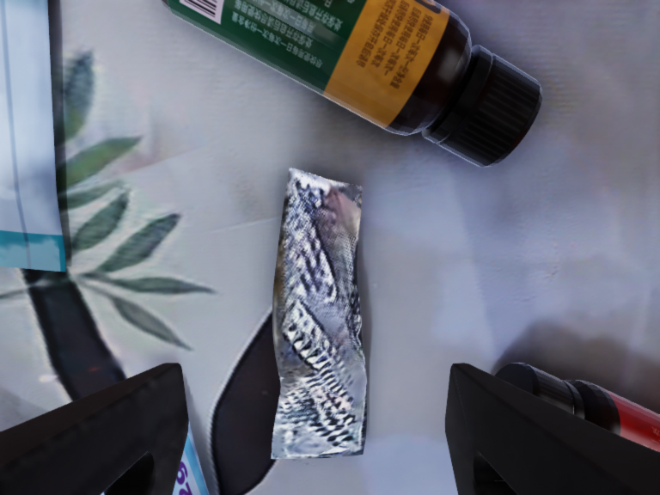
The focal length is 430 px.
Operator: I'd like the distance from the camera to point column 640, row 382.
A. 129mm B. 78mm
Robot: A
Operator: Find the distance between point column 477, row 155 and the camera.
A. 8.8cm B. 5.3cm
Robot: A
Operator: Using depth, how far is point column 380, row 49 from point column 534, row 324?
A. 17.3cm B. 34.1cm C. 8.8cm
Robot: C
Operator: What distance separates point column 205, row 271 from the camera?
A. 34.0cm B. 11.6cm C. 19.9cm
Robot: B
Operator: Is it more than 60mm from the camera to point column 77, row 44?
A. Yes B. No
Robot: A
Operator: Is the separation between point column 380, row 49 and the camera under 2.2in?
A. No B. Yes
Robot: A
